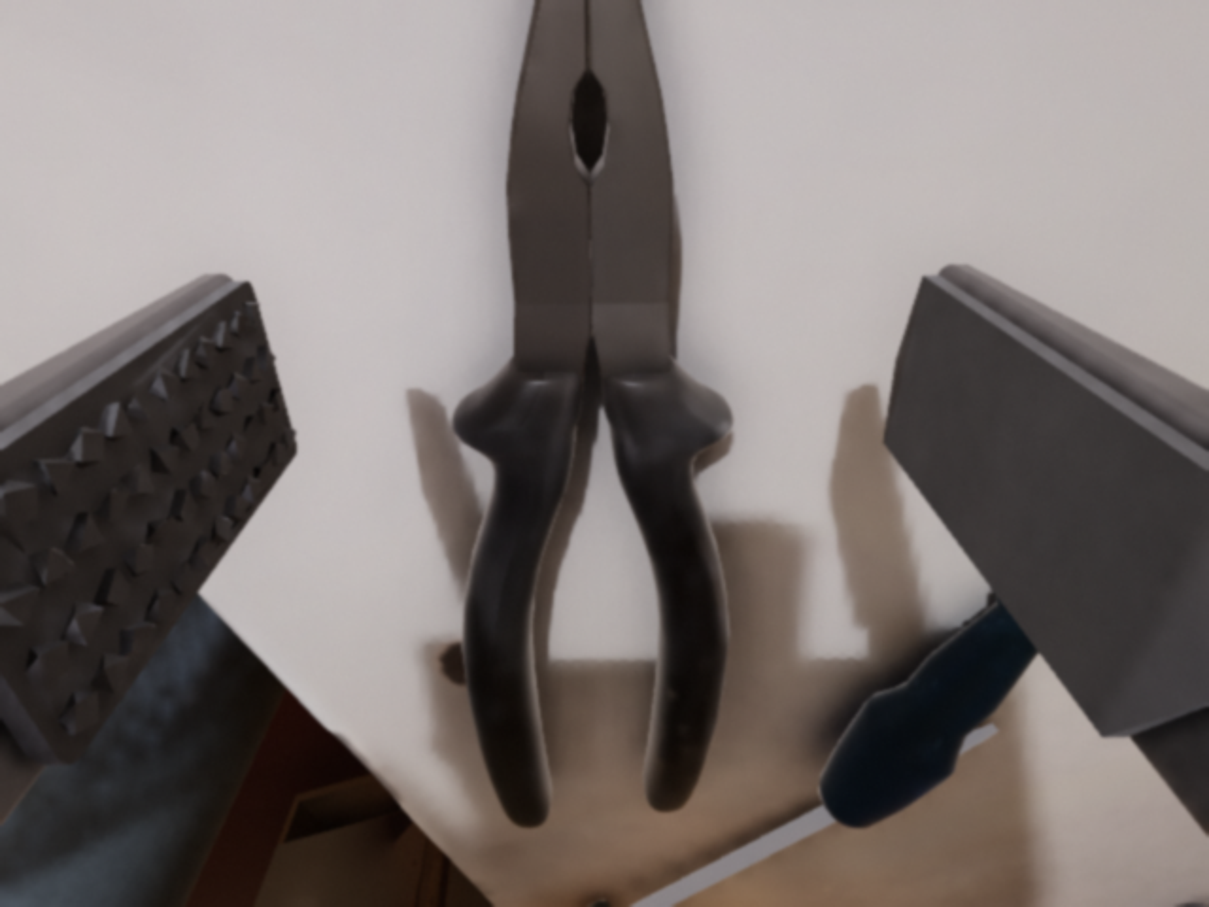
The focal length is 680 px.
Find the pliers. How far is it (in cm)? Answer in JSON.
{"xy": [588, 274], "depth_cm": 11.3}
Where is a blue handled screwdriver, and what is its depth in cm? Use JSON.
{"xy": [877, 777], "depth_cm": 18.1}
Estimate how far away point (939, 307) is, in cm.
8.0
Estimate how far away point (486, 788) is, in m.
0.217
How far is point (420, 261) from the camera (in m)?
0.129
